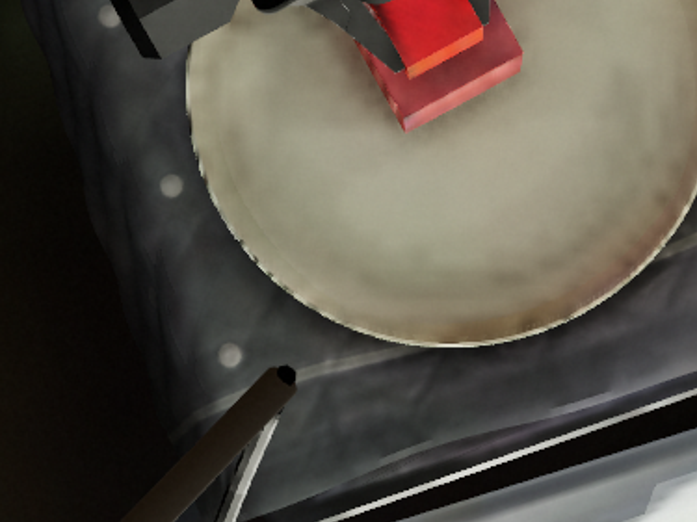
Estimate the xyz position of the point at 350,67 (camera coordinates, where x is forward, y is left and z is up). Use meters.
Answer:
(1.078, -0.001, 0.073)

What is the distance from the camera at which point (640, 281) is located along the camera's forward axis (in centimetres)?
107.0

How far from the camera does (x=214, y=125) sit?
1067 mm

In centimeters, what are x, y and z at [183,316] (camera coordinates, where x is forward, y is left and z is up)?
(108.0, 6.3, -2.1)

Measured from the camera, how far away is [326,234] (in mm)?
1072

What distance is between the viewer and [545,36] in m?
1.07

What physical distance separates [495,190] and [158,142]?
129 millimetres

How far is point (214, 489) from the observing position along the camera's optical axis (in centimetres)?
109.9

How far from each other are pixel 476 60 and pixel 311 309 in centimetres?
11.9

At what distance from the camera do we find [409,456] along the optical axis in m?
1.07

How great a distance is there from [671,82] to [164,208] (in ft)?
0.65

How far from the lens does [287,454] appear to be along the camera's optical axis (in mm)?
1069

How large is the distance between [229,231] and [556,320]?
0.13 m

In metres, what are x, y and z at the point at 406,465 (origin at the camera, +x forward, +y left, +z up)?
(1.075, -0.022, -0.077)

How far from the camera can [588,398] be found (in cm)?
106.1

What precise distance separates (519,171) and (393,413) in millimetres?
102

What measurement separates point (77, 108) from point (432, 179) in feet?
0.49

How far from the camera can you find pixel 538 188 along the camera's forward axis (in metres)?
1.07
